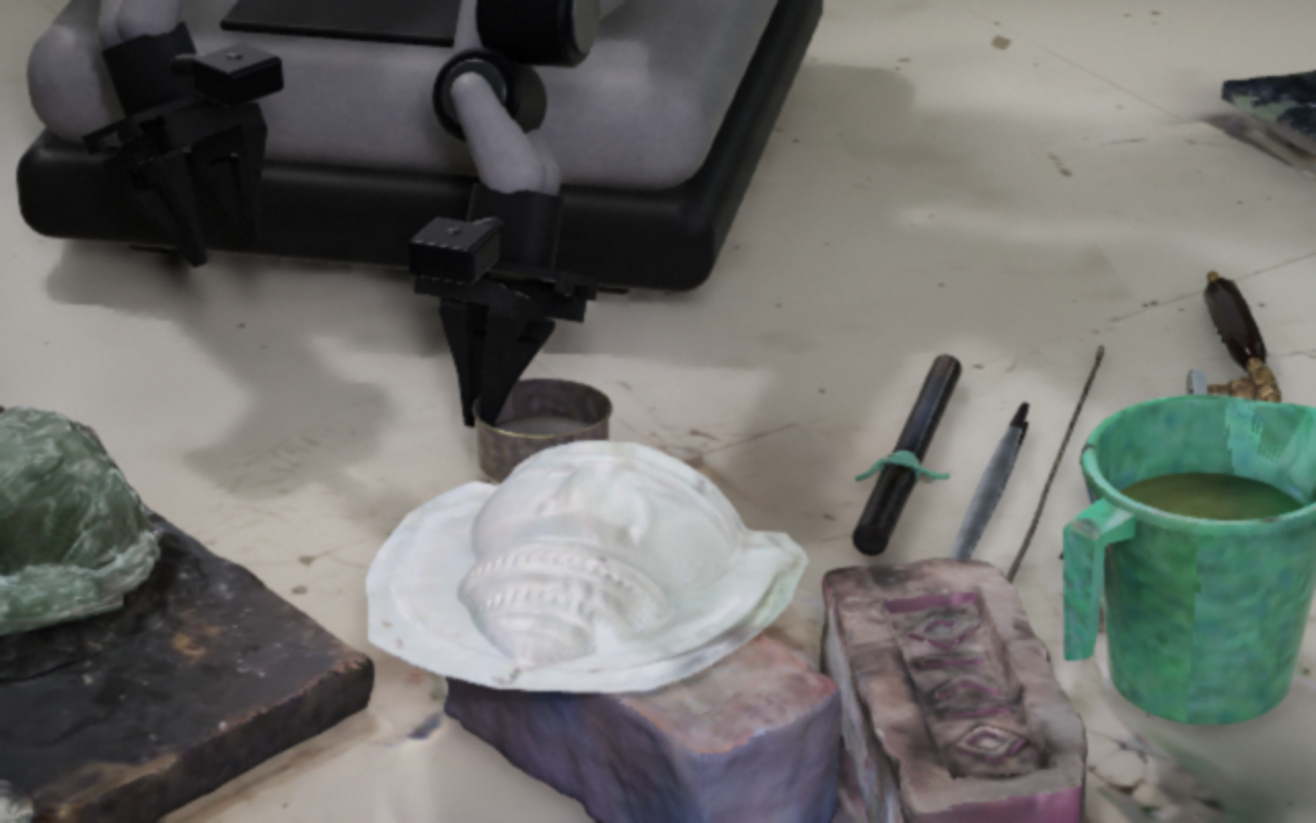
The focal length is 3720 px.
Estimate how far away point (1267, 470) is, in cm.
213.3
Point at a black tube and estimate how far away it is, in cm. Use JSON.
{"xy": [881, 515], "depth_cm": 225.9}
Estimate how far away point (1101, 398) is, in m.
2.435
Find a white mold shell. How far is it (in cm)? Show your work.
Location: (675, 570)
Opposite edges: (374, 560), (803, 572)
Apparent size = √((803 − 374)² + (572 − 560)²) = 429 px
Physical size ≈ 24.1 cm
Distance = focal length × physical size / apparent size = 3720 × 24.1 / 429 = 209.0 cm
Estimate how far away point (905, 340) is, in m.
2.508
